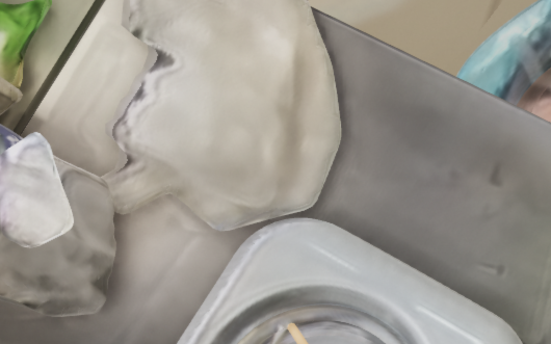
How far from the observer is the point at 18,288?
4.123ft

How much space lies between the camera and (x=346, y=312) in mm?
1216

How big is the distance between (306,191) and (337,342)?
9.9cm

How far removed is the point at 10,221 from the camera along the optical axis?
1219 mm

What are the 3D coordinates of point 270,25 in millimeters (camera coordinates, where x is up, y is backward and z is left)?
(91, -1310, 3)

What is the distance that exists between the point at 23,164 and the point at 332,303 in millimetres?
197

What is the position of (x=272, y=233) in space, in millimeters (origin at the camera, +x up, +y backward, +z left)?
(-36, -1245, 2)

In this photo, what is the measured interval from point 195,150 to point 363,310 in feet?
0.50

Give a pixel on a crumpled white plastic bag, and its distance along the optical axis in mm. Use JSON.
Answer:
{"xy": [190, 114], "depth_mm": 1295}

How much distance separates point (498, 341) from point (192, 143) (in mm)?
229

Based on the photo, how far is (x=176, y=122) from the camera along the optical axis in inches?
50.97

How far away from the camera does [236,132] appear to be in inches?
50.66

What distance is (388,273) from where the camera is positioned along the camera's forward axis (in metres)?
1.23

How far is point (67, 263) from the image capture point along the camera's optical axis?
4.146 ft

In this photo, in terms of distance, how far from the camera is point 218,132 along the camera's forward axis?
1288 millimetres
